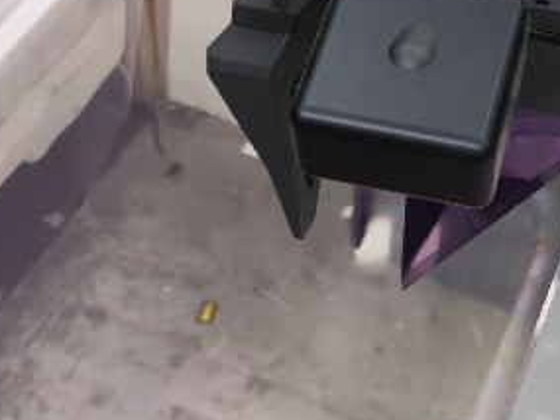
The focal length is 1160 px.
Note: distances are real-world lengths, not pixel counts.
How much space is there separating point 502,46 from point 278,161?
4.80 inches

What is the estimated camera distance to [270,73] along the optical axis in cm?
31.0

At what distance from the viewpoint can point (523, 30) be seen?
0.761 ft

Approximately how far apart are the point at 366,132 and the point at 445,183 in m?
0.02

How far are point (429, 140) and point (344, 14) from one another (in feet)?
0.12

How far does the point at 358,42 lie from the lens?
23.2 centimetres

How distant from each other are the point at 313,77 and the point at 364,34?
0.048 ft

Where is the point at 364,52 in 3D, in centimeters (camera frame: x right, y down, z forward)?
(1.7, -3.2, 23.1)

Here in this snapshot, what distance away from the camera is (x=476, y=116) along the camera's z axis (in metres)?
0.22

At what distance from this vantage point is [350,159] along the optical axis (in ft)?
0.76

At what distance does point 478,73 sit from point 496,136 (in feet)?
0.05

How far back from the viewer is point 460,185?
0.743 feet

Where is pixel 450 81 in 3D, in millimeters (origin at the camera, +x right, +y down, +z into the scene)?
(33, -25, 225)

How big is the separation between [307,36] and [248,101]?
3.1cm

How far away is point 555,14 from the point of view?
10.93 inches

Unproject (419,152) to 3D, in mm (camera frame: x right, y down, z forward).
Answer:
(27, -11, 221)

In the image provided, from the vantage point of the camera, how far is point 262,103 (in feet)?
1.05

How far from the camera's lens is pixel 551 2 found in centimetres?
28.1
